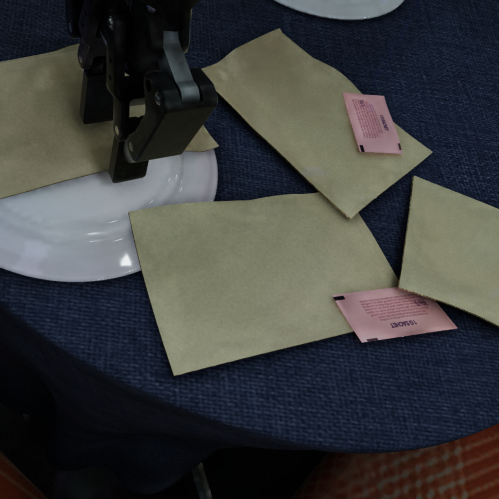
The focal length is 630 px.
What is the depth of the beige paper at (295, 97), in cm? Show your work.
Real size ≈ 16.4 cm
Opposite edges: (239, 46), (391, 186)
Size in the image = √((391 - 239)² + (186 - 46)²) = 207 px
Distance = focal length × real size / size in the image = 630 × 16.4 / 207 = 49.9 cm
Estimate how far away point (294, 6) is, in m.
0.55
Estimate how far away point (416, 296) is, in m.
0.41
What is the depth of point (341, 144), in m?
0.47
